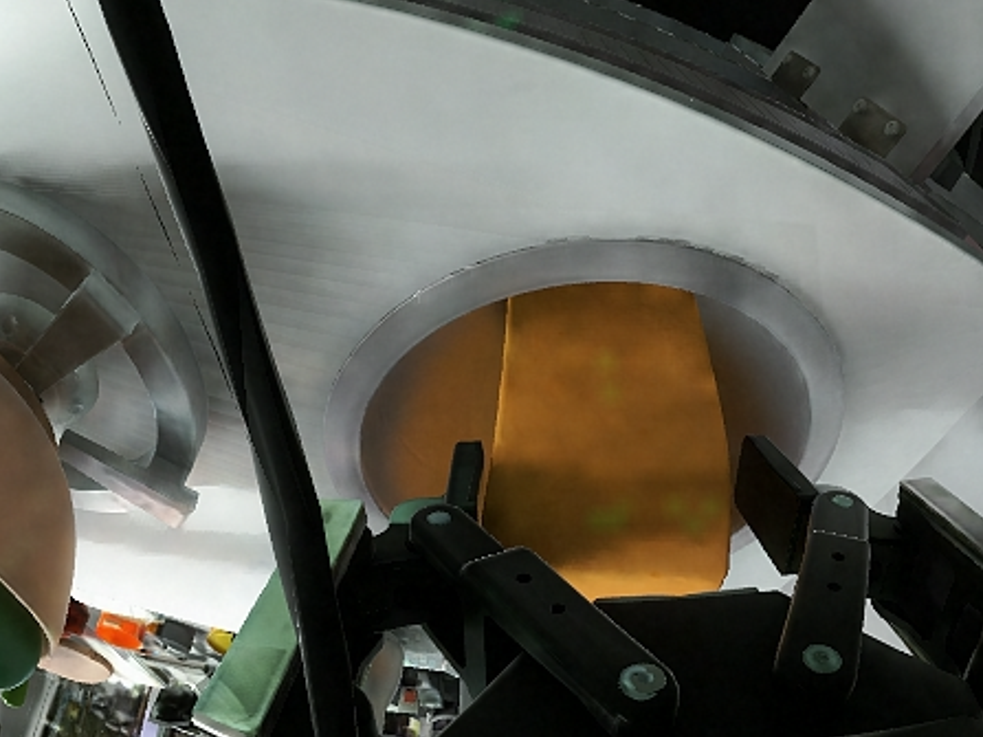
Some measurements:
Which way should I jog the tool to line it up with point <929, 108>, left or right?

I'm going with right.

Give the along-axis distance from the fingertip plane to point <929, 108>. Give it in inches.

That'd be 3.3 in.

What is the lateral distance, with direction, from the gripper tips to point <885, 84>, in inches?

Best guess: 6.1 in right.

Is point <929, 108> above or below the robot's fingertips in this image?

Point <929, 108> appears above the robot's fingertips in the image.

